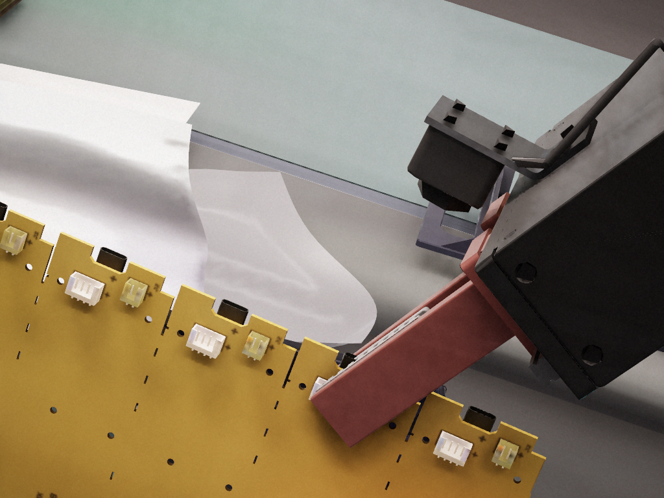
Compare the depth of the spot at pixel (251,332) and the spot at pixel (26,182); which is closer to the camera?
the spot at pixel (251,332)
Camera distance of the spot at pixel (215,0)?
58.7 in
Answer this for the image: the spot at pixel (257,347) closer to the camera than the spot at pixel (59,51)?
yes
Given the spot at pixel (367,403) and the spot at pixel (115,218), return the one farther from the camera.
the spot at pixel (115,218)
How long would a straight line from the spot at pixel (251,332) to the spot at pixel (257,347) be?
0.2 in
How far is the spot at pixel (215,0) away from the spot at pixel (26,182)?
20.1 in
